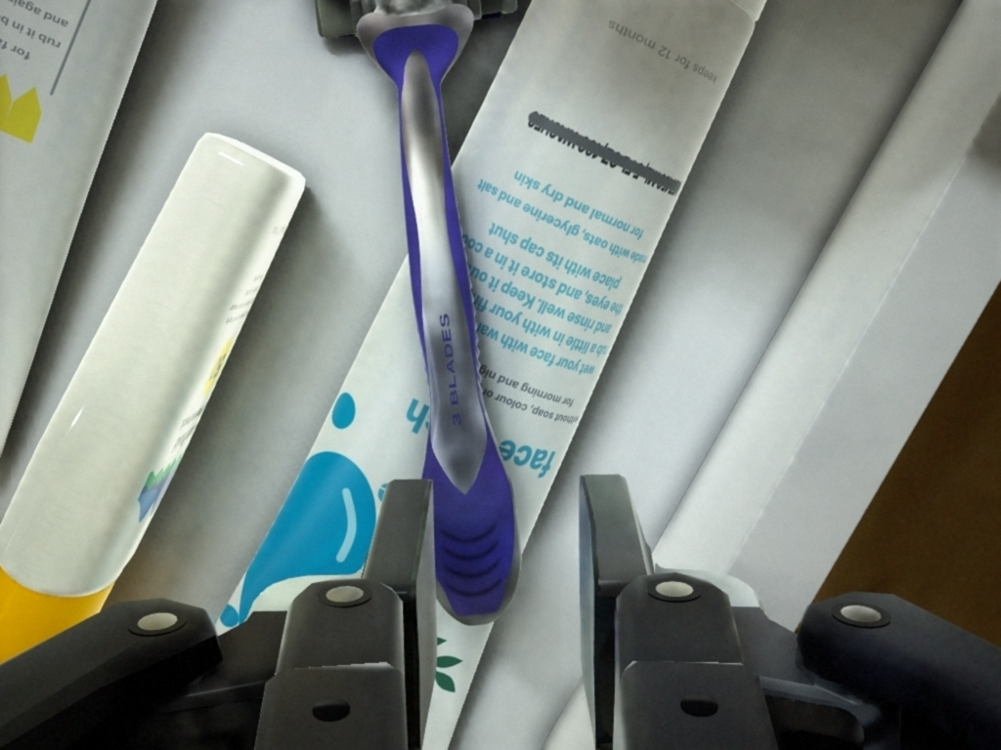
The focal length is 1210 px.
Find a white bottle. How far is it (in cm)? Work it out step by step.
Pixel: (92, 526)
Edge pixels: (39, 592), (260, 151)
Size in pixels = √((260 − 39)² + (592 − 151)²) = 493 px
Physical size ≈ 8.8 cm
Distance = focal length × physical size ÷ size in pixels = 1210 × 8.8 ÷ 493 = 21.6 cm
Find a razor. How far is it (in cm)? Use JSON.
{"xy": [417, 51], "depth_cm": 21.8}
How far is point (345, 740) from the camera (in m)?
0.094
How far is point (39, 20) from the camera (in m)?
0.217
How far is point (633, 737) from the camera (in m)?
0.095
